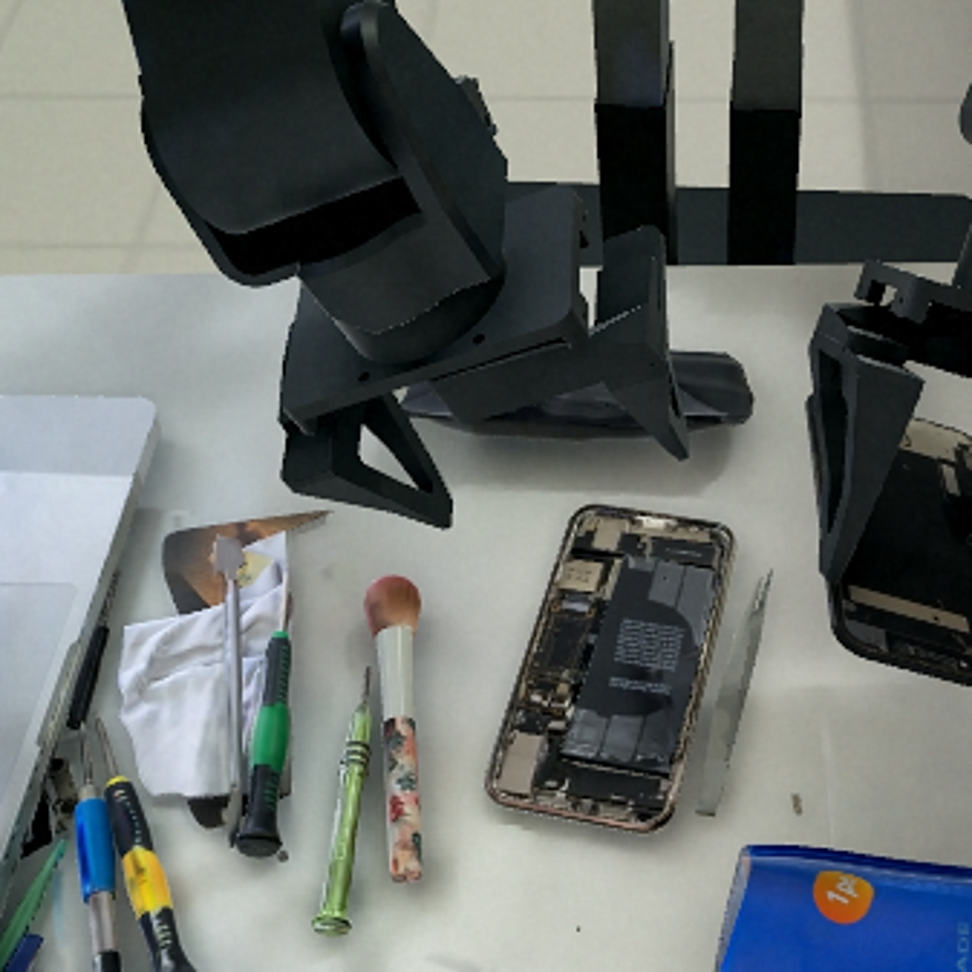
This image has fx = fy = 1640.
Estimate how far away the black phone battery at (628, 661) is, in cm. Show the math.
True size ≈ 4.4 cm
Edges: (591, 652), (695, 679)
Size in pixels = √((695 - 591)² + (679 - 652)²) = 107 px
Distance = focal length · true size / size in pixels = 1640 · 4.4 / 107 = 67.4 cm
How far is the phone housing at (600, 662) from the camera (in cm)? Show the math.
True size ≈ 7.5 cm
Edges: (528, 645), (703, 687)
Size in pixels = √((703 - 528)² + (687 - 645)²) = 180 px
Distance = focal length · true size / size in pixels = 1640 · 7.5 / 180 = 68.3 cm
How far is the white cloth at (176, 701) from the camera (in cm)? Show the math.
True size ≈ 4.1 cm
Edges: (124, 704), (227, 700)
Size in pixels = √((227 - 124)² + (704 - 700)²) = 103 px
Distance = focal length · true size / size in pixels = 1640 · 4.1 / 103 = 65.3 cm
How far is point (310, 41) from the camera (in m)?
0.436
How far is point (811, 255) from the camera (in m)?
1.554
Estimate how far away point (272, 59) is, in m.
0.440
